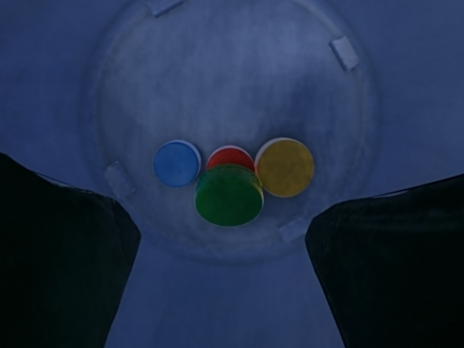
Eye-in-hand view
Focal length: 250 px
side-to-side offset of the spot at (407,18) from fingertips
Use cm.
9.6 centimetres right

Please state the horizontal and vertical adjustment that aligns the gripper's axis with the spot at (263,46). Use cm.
2.8 centimetres right, then 4.7 centimetres up

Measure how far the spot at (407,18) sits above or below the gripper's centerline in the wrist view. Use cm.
7.4 centimetres up

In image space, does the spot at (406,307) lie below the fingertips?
yes

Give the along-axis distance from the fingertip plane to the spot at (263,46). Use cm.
11.1 centimetres

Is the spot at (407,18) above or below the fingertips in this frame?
above

